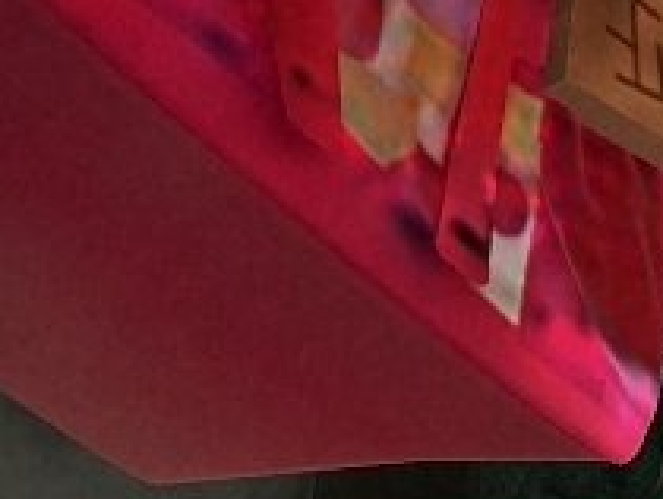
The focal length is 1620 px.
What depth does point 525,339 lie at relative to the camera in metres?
0.547

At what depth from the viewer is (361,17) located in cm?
53.7

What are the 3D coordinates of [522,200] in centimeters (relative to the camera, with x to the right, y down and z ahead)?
(6.6, -1.7, 55.9)

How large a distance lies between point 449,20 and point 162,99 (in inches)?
4.71

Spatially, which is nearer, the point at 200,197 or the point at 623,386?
the point at 200,197

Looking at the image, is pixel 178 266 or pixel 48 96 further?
pixel 178 266

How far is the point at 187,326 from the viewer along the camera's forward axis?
611 mm

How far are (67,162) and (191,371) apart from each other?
127 mm

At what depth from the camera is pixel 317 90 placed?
50.0 centimetres

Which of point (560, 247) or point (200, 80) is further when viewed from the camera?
point (560, 247)

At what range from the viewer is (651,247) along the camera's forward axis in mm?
603

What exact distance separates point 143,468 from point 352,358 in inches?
8.49

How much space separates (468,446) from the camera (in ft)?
1.973

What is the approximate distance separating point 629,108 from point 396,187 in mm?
109

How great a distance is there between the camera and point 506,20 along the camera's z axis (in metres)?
0.568

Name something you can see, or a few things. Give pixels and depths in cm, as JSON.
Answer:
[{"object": "small brown block", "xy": [639, 86], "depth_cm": 59.1}]

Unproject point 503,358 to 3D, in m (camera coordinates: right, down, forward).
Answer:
(0.057, 0.036, 0.539)

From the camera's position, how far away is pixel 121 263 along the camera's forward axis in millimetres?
591
